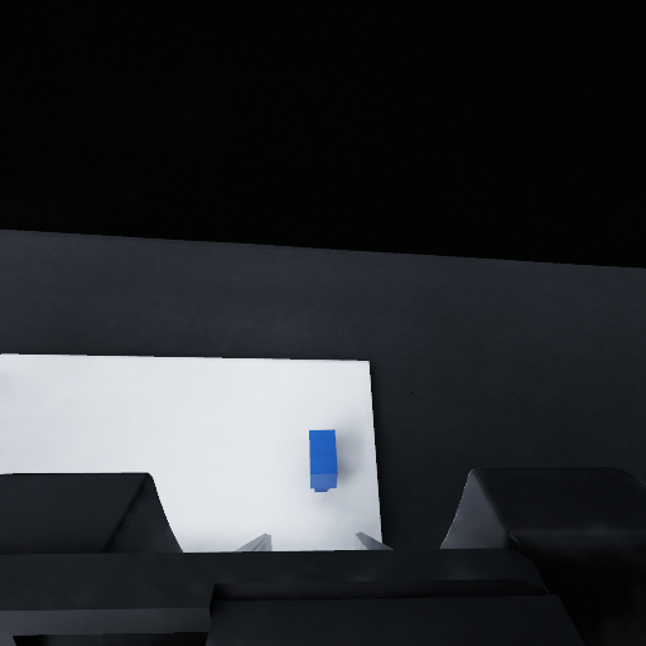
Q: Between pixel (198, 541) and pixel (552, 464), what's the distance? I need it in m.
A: They're about 0.178 meters apart.
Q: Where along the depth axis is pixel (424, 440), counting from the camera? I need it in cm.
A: Approximately 23.2 centimeters.
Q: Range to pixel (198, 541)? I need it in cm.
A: 19.1 centimeters or so.
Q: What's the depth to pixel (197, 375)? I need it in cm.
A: Depth: 25.1 centimeters.
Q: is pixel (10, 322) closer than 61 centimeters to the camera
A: yes
